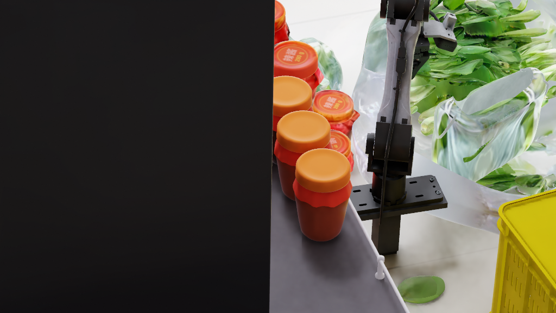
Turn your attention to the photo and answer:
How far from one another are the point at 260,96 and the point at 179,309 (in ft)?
1.248

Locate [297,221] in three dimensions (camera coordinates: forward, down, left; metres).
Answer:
(3.444, 0.104, -0.032)

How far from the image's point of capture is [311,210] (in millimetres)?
3351

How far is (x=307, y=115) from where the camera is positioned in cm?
344.0

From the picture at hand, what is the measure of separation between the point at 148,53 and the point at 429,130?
1625 mm

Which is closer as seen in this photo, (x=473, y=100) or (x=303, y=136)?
(x=303, y=136)

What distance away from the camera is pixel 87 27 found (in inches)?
107.21

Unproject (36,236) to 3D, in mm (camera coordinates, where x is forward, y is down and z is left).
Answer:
(2914, 108, 329)

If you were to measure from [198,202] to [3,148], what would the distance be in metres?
0.308

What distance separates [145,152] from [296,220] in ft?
2.001

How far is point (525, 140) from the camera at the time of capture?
13.993ft

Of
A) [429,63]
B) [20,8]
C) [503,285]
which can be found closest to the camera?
[20,8]

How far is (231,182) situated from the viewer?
9.723 feet

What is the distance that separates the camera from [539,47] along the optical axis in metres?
4.474

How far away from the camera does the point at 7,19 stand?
2.677m

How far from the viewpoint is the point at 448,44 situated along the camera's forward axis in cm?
431.4

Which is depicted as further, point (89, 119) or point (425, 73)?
point (425, 73)
